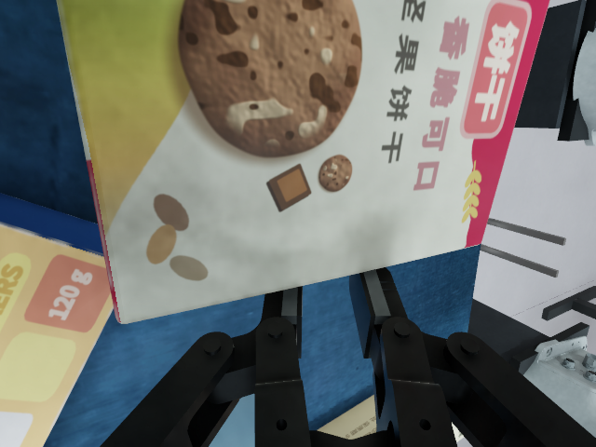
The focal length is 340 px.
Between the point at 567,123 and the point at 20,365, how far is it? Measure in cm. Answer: 57.2cm
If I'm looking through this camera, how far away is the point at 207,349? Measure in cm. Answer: 9.7cm
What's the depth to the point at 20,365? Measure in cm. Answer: 17.7cm
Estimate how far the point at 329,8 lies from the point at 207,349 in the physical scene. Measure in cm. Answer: 9.7cm
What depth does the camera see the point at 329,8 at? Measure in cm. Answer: 8.6cm
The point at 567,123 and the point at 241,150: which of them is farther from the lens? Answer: the point at 567,123
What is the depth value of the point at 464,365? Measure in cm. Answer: 9.5cm
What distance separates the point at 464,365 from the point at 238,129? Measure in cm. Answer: 8.9cm
